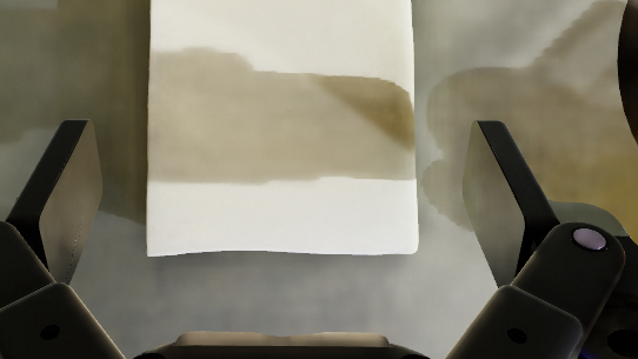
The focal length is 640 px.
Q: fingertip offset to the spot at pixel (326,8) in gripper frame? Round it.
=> right by 1 cm, up by 3 cm and forward by 1 cm
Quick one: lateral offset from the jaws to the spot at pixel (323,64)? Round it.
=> right by 1 cm
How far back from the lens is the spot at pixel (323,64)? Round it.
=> 16 cm
